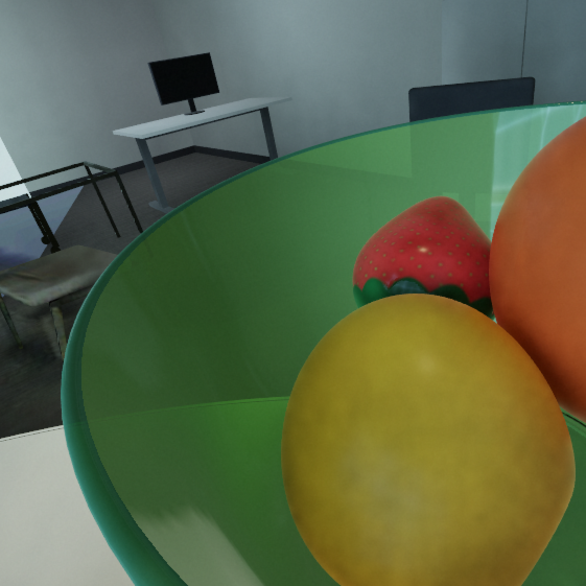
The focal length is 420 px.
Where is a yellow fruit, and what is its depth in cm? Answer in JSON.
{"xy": [448, 446], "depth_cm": 6.4}
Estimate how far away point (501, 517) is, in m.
0.062
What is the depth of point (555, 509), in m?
0.066
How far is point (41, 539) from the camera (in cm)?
12.3
